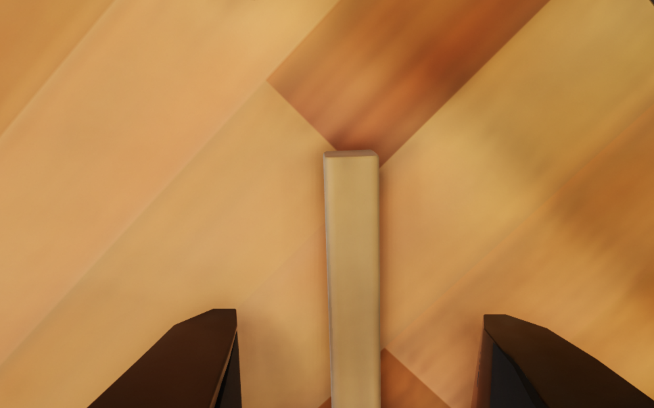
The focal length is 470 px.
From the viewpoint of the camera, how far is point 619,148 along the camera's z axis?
3.89 inches

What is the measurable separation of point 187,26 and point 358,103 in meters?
0.036

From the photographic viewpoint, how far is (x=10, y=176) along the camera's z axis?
0.096m

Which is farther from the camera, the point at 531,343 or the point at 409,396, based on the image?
the point at 409,396

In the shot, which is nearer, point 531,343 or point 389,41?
point 531,343

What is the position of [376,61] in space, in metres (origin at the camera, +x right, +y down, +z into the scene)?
(0.010, -0.028, 0.093)

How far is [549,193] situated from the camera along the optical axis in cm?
10.0

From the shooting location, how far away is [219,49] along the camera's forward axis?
0.092 metres

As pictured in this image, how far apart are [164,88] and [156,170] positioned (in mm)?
17

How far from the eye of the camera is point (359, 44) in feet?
0.303

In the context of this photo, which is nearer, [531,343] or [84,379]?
[531,343]

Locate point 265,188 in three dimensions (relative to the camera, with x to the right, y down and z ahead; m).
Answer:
(-0.013, -0.003, 0.098)

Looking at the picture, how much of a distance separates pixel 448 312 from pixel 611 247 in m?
0.038

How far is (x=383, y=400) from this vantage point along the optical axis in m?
0.110

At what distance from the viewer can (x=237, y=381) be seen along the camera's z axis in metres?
0.074

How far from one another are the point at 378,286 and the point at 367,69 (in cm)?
4.3

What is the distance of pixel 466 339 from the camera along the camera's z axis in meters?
0.107

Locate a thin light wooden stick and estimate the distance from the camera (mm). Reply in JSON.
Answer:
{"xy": [353, 248], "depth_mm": 91}
